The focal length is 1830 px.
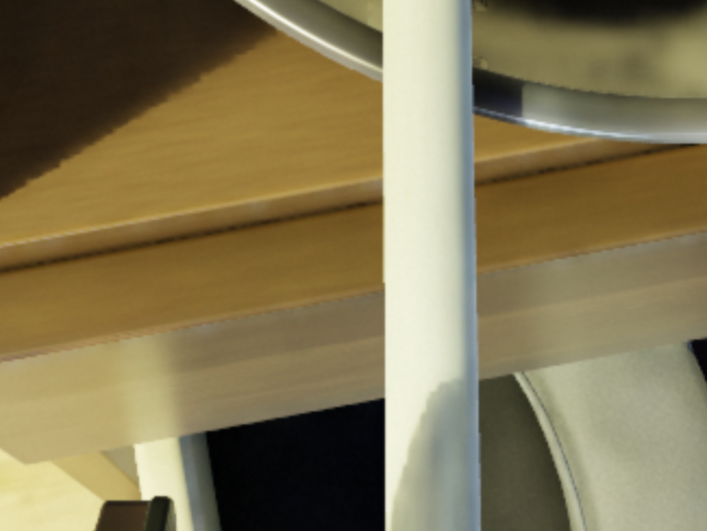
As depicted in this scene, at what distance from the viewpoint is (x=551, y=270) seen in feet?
1.08

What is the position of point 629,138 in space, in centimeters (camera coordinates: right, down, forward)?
(3.5, -1.6, 23.2)

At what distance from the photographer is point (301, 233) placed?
0.32m

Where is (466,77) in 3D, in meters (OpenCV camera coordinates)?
(0.014, -0.023, 0.225)

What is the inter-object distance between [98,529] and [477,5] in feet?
0.52

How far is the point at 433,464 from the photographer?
210 millimetres

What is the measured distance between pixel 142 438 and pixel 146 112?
0.436 ft

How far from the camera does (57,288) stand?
0.32 metres

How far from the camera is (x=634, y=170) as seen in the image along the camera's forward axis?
12.68 inches

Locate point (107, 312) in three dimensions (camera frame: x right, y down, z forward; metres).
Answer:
(-0.043, 0.008, 0.317)

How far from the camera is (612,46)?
0.30 m

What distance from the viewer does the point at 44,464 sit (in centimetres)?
140.7

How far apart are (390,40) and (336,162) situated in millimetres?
86

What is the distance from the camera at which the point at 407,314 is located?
0.707 ft

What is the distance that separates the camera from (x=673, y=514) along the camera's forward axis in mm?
526
